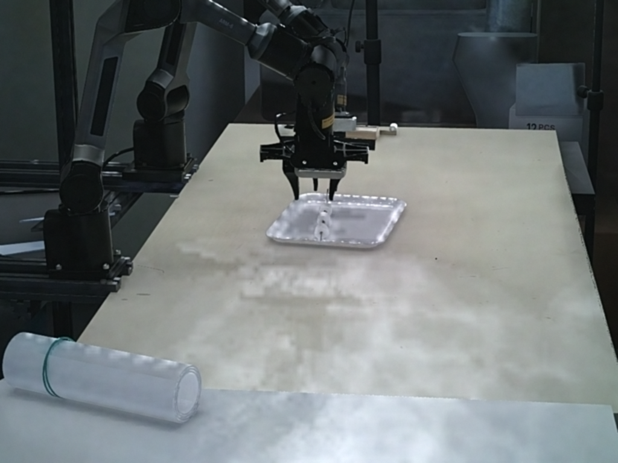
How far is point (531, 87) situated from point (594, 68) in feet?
2.37

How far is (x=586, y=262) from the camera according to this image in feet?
6.92

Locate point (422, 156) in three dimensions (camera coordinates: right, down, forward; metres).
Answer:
(0.224, -0.148, 2.723)

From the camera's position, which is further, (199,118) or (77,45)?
(199,118)

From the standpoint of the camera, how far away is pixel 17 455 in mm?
1482

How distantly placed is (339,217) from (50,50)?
177.2cm

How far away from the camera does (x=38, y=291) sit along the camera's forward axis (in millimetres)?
2006

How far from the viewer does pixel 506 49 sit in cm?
380.4

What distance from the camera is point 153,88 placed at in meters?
2.49

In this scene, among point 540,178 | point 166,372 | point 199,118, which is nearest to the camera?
point 166,372

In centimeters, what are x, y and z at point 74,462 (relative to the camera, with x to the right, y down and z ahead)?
(-24.9, 24.6, 146.5)

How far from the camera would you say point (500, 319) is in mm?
1885

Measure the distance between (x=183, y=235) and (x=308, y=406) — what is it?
70.7 centimetres

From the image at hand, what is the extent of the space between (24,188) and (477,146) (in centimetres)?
90.4

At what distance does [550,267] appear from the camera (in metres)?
2.09

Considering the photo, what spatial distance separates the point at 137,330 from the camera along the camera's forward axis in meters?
1.85
